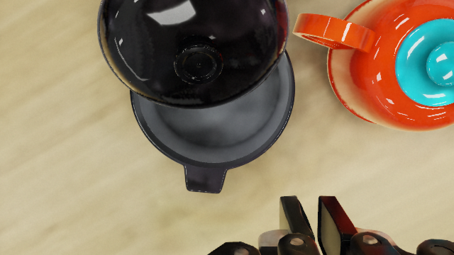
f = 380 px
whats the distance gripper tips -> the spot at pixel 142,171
Close to 22.2cm.

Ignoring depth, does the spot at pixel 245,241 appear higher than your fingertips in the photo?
No.

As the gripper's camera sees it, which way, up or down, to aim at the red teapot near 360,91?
Move up in the image.

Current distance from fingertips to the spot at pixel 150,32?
I'd put it at 14.4cm.

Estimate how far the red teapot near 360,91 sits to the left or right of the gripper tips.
Estimate: 5.7cm right.

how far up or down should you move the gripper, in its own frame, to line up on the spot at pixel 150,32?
The gripper should go 7.9cm up.

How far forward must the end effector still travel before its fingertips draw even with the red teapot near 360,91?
Around 11.6cm to go.

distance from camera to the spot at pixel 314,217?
The spot at pixel 314,217 sits about 36.1cm away.

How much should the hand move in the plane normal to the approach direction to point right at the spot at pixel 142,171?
Move 11.6cm left and 4.4cm down.

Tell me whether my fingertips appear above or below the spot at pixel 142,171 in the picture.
The fingertips appear below the spot at pixel 142,171 in the picture.

